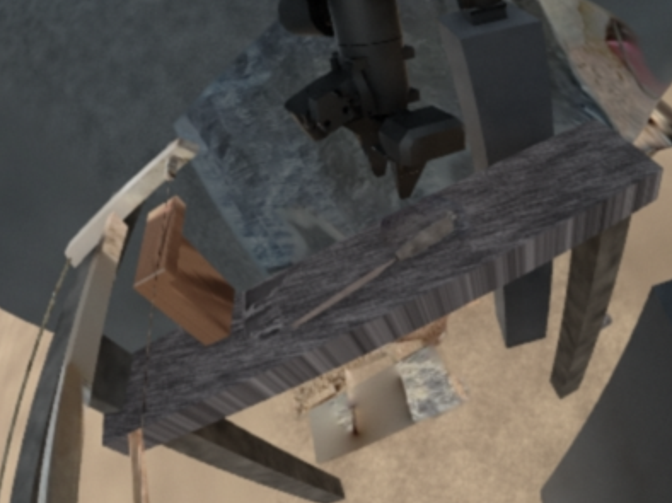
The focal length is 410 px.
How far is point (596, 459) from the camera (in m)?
0.394
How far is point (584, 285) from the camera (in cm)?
63.7
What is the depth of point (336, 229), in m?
1.362
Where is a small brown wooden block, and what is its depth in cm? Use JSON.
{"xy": [193, 275], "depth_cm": 51.7}
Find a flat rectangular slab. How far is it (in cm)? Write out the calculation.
Location: (405, 379)
Edge pixels: (312, 438), (448, 370)
Apparent size = √((448 − 312)² + (438 − 370)²) = 152 px
Physical size ≈ 50.0 cm
Distance = focal length × physical size / apparent size = 410 × 50.0 / 152 = 134.9 cm
